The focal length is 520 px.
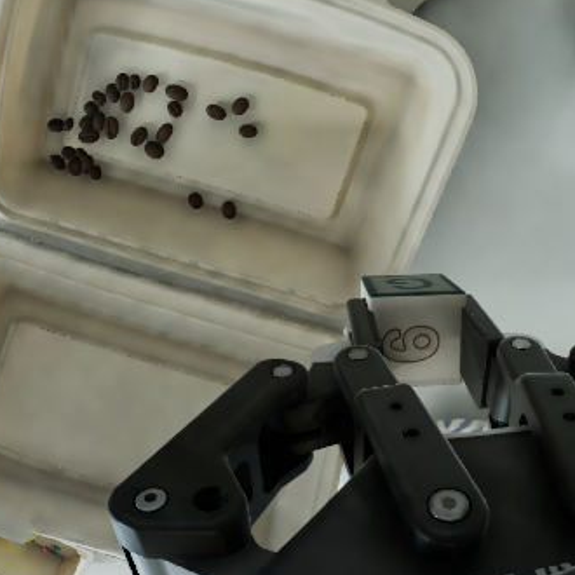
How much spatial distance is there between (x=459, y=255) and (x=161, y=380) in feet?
0.619

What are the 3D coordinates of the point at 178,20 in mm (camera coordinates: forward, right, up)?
(251, -60, 143)

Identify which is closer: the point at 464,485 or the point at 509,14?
the point at 464,485

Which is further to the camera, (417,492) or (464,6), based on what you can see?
(464,6)

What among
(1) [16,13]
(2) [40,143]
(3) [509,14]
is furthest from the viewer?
(2) [40,143]

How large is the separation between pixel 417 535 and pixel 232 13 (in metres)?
0.259

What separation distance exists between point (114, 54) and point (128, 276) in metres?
0.122

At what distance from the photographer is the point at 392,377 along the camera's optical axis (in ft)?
0.365

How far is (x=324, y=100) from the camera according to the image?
0.263 meters

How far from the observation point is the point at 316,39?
0.828 feet

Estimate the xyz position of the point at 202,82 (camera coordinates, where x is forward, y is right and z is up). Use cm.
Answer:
(26.2, -4.6, 10.9)

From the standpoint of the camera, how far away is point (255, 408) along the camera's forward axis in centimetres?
10.4

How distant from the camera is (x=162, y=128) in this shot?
0.268 metres

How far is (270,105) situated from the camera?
0.872 feet

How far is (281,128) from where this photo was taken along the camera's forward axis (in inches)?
10.66

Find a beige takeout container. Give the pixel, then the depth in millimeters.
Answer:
(373, 121), 271 millimeters

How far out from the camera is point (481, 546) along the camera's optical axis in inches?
2.62

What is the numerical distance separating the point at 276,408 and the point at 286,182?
0.193 m
